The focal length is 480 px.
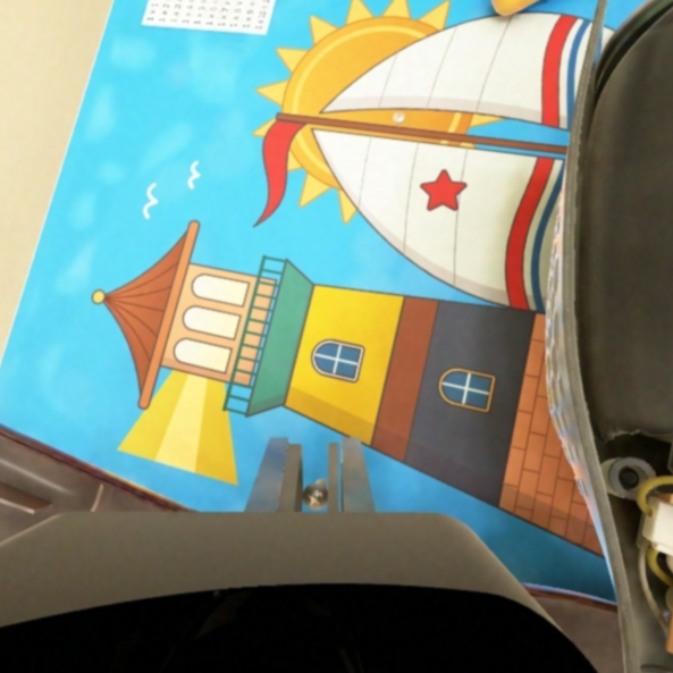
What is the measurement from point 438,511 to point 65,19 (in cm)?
37.9

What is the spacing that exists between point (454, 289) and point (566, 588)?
11.7 cm

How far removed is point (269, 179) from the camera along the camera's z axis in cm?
21.7

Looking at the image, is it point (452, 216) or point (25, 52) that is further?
point (25, 52)

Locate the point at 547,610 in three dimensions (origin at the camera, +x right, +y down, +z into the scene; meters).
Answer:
(0.067, 0.087, 0.153)

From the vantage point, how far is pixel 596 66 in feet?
0.447

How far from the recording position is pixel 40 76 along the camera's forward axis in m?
0.310

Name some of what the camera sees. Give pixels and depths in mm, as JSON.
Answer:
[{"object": "screw", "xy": [320, 498], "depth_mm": 104}]

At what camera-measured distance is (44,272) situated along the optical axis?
0.755ft

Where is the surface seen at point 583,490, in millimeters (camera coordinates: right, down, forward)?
(54, 34, 104)

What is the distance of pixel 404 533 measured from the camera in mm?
21

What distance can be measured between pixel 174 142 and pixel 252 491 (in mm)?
197

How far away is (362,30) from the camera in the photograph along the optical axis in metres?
0.221

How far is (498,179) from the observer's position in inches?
7.84

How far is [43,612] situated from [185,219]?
22.5 cm

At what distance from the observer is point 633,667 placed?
92 millimetres

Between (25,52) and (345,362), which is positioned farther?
(25,52)

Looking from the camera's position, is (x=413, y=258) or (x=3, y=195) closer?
(x=413, y=258)
